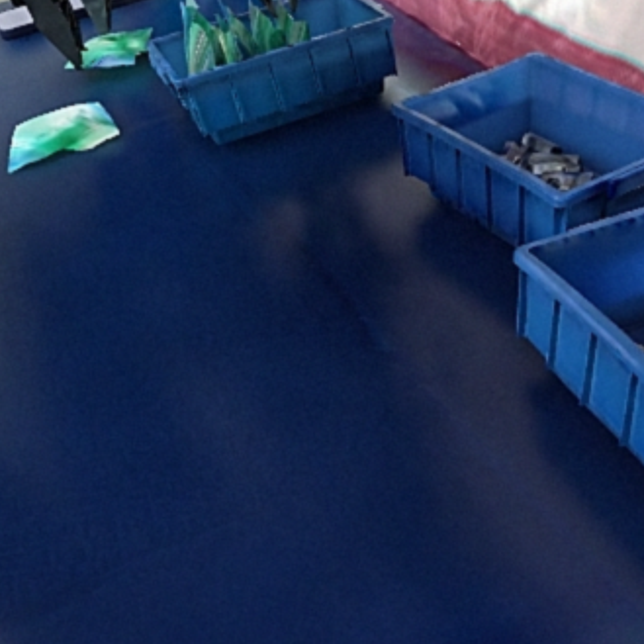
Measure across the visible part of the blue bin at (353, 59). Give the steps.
Real span ~ 15.5 cm
Edges: (172, 95), (391, 33)
Span in pixels = sqrt((391 - 172)**2 + (95 - 33)**2) = 228 px
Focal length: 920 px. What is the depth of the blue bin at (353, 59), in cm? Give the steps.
Depth = focal length * real span / span in pixels = 920 * 15.5 / 228 = 62.5 cm
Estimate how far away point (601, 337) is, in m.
0.31
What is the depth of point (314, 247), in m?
0.49
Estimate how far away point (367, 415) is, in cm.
37.9
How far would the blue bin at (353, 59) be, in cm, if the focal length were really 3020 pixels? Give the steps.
Depth = focal length * real span / span in pixels = 3020 * 15.5 / 228 = 205.3 cm
